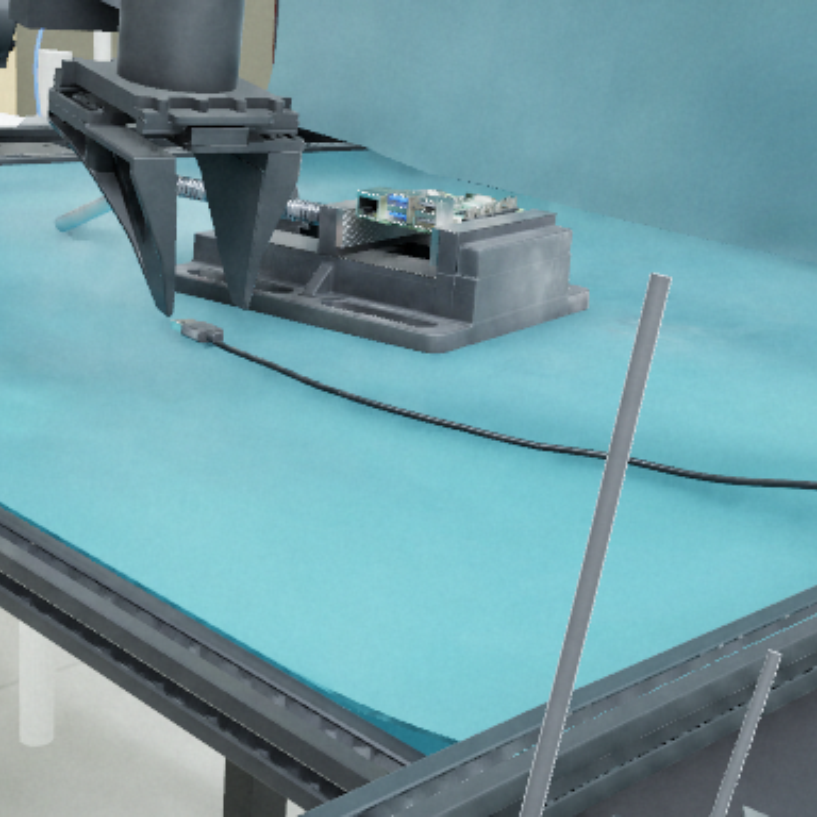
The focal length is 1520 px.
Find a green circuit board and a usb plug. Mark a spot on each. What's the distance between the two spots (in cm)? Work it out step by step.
Green circuit board: at (415, 203), depth ≈ 78.4 cm
Usb plug: at (213, 335), depth ≈ 72.9 cm
Difference in the image plane ≈ 11.7 cm
Depth difference = 78.4 − 72.9 = 5.5 cm
Straight-line distance = √(difference in the image plane² + depth difference²) = √(11.7² + 5.5²) = 12.9 cm
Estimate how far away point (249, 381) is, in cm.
68.0
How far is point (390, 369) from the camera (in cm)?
72.1
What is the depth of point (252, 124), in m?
0.704
